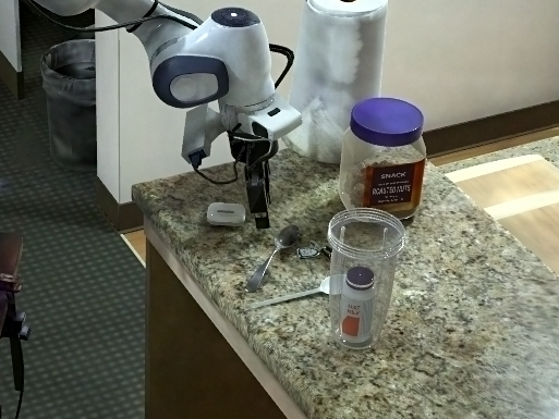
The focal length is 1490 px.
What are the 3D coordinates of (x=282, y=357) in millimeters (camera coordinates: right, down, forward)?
(5, 208, 2088)

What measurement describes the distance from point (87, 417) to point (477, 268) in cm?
137.7

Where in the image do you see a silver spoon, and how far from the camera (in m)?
(287,233), 2.328 m

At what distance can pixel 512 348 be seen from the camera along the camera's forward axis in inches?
83.93

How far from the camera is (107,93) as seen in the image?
3.831 metres

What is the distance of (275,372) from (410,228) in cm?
40.3

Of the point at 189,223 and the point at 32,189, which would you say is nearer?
the point at 189,223

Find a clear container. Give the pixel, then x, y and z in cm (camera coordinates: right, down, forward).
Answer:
[371, 232], at (12.8, 3.2, 208.4)

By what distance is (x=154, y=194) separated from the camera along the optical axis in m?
2.412

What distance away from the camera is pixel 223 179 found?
2.460 m

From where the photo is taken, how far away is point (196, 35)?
2158 millimetres

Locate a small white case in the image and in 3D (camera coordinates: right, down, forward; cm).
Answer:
[231, 213], at (-7.5, 0.7, 233.9)

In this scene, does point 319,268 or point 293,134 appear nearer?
point 319,268

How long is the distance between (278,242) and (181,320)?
1.176 ft

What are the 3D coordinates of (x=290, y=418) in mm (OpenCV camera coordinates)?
(15, 296, 2107)

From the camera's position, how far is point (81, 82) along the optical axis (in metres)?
4.048

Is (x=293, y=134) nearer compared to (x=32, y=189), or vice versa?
(x=293, y=134)

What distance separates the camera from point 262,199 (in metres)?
2.262

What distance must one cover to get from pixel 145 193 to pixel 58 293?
1.408m

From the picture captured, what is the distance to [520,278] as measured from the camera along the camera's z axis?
7.466 ft

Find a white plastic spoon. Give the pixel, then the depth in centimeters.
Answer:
(325, 290), 221.4 centimeters
